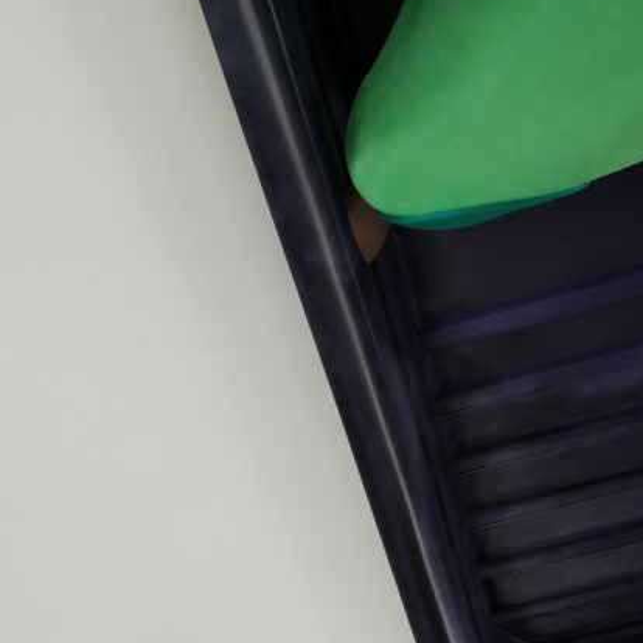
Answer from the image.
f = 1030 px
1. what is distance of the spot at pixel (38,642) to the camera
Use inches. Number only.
10.3
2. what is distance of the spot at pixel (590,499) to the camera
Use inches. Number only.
9.6
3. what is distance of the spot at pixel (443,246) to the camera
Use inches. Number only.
8.4
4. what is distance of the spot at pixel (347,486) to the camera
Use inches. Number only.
9.6
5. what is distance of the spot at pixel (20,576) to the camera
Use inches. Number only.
9.9
